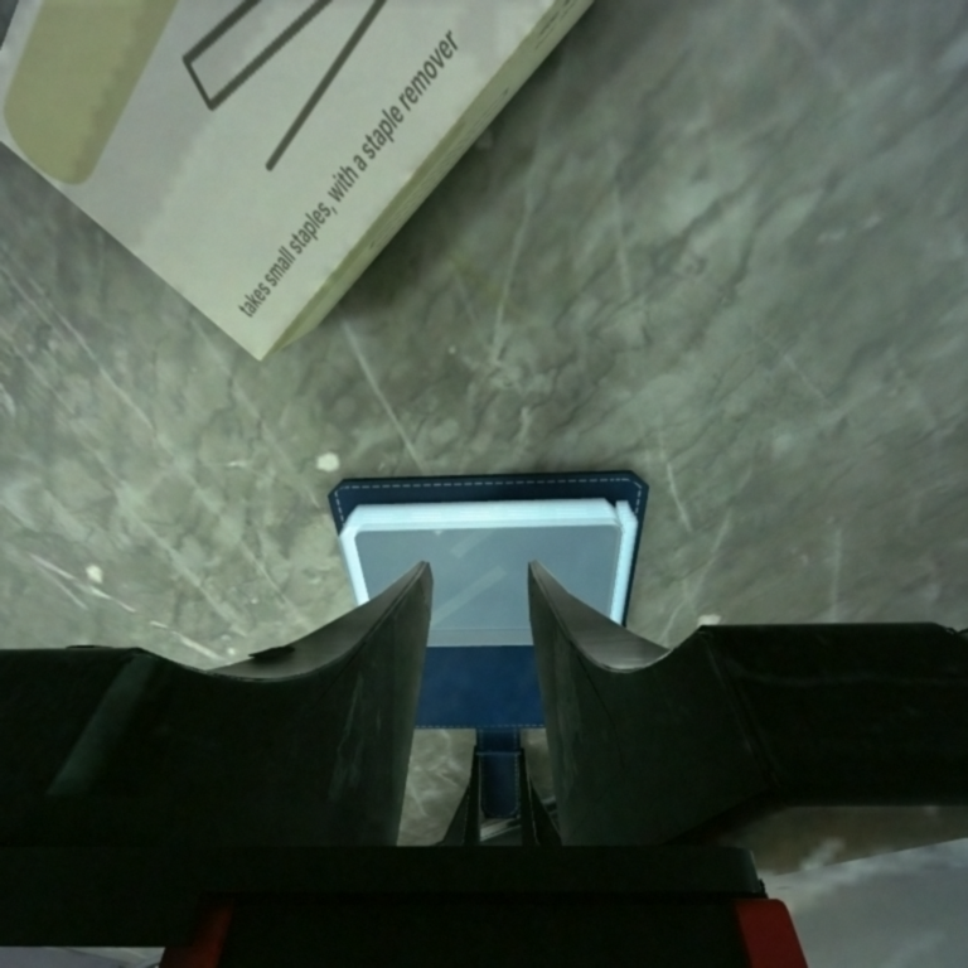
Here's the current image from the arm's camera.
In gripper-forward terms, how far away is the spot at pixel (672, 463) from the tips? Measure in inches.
0.9
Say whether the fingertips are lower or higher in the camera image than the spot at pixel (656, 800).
higher
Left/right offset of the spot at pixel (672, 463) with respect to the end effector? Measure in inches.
right: 2.5
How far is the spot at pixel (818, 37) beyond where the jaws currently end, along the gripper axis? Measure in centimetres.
4.7
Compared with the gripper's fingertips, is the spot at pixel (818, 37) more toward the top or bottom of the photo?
top
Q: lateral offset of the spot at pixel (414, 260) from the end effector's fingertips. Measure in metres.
left: 0.016
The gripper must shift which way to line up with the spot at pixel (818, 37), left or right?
right
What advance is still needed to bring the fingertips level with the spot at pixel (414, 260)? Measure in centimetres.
3.8
